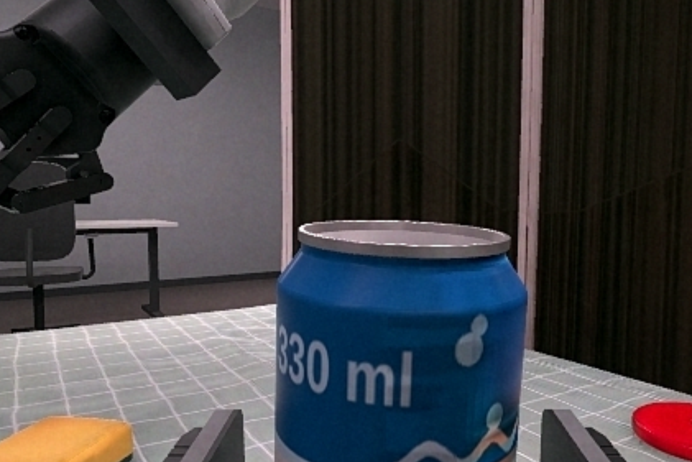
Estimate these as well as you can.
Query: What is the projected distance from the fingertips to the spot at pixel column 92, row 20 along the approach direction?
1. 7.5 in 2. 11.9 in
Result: 1
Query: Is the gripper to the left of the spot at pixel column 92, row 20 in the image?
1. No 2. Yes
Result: 1
